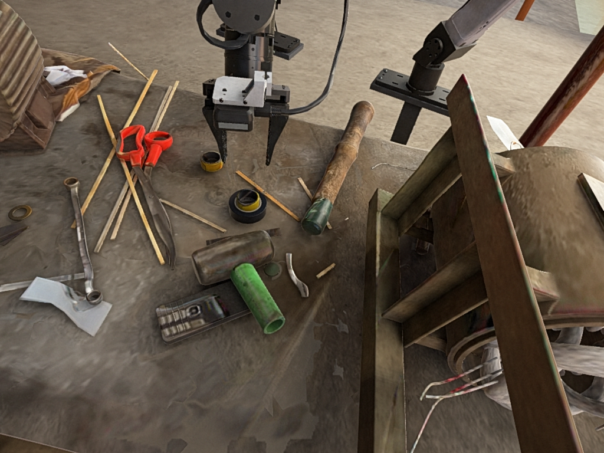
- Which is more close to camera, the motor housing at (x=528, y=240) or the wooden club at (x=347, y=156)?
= motor housing
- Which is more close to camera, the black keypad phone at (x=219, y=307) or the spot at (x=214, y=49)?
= black keypad phone at (x=219, y=307)
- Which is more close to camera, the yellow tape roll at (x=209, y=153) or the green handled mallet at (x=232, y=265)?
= green handled mallet
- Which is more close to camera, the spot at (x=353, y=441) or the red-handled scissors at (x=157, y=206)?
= spot at (x=353, y=441)
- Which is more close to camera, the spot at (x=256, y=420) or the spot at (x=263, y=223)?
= spot at (x=256, y=420)
